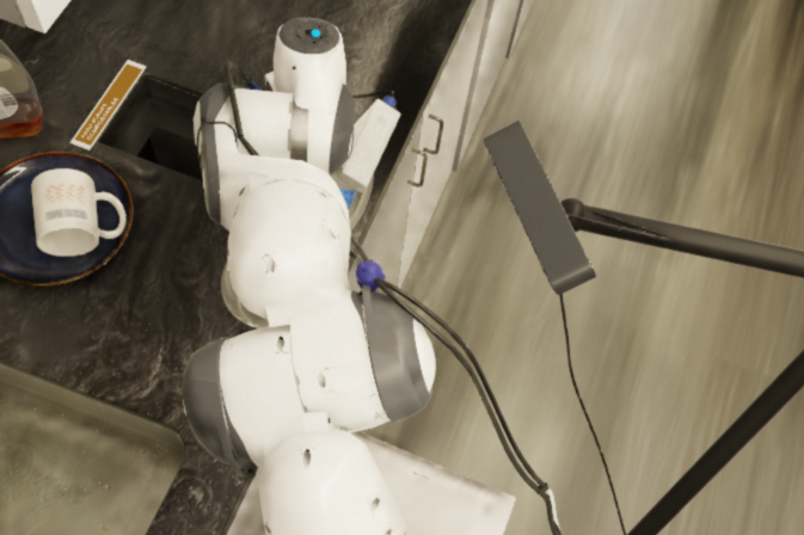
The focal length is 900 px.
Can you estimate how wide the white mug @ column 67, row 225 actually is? 12 cm
